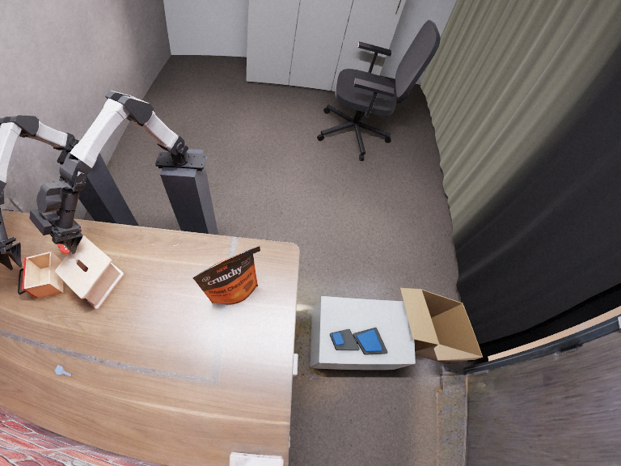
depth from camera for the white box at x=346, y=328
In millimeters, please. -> About 1524mm.
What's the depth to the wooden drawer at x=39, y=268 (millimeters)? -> About 841mm.
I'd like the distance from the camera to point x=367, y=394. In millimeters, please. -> About 1635mm.
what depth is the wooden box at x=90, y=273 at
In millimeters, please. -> About 780mm.
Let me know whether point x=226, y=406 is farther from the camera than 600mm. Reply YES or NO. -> YES.
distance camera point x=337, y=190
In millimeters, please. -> About 2291mm.
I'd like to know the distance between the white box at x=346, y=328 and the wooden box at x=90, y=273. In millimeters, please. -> About 1158mm.
